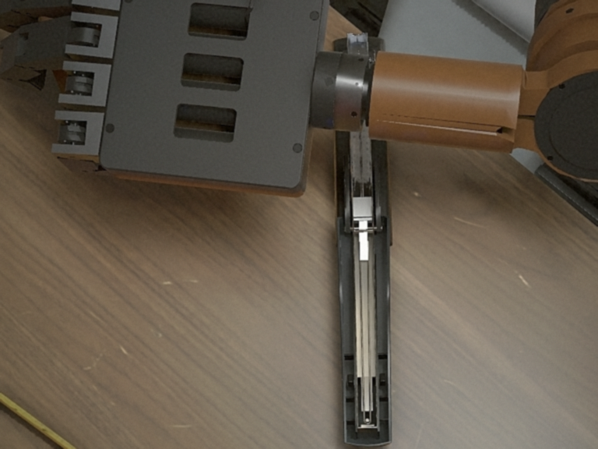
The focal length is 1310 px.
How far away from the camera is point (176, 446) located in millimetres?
844

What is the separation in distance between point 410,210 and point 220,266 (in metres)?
0.133

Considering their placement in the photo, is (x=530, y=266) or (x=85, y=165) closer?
(x=85, y=165)

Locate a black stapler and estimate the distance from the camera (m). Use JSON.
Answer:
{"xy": [369, 263], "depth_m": 0.854}

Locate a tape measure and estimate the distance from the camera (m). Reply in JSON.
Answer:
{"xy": [5, 399], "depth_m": 0.853}

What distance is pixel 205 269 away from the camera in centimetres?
88.3

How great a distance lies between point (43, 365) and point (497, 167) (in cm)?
33.2

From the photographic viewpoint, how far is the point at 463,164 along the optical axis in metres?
0.895

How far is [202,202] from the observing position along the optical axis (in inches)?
35.38

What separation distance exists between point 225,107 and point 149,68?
0.051m

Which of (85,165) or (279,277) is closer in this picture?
(85,165)

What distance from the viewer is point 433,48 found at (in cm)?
131.0

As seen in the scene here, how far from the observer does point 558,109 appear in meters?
0.734

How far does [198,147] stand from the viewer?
75.1cm

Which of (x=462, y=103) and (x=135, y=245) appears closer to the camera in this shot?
(x=462, y=103)

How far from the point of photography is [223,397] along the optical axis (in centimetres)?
85.3

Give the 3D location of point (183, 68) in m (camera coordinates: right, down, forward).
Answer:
(-0.068, -0.091, 0.772)

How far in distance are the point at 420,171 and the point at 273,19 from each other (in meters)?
0.188

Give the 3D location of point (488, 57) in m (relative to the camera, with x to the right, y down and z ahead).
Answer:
(0.182, -0.160, 1.262)
